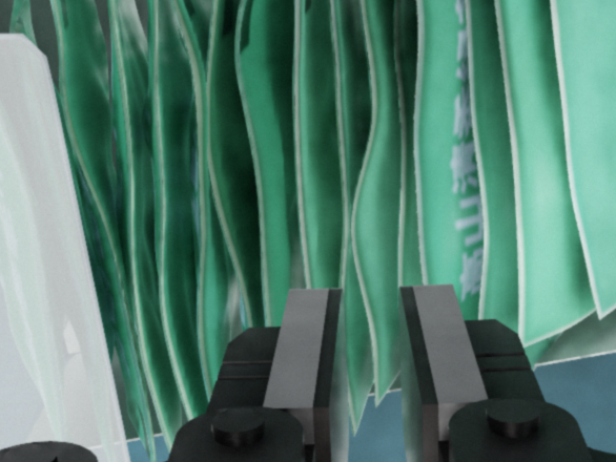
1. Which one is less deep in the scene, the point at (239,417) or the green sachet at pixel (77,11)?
The point at (239,417).
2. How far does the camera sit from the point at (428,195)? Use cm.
21.3 centimetres.
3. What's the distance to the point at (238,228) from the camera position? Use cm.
20.3 centimetres.
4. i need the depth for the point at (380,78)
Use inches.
8.0 inches.
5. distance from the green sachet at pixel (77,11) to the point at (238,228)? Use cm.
4.5 centimetres.
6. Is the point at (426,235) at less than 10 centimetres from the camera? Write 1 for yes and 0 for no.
0
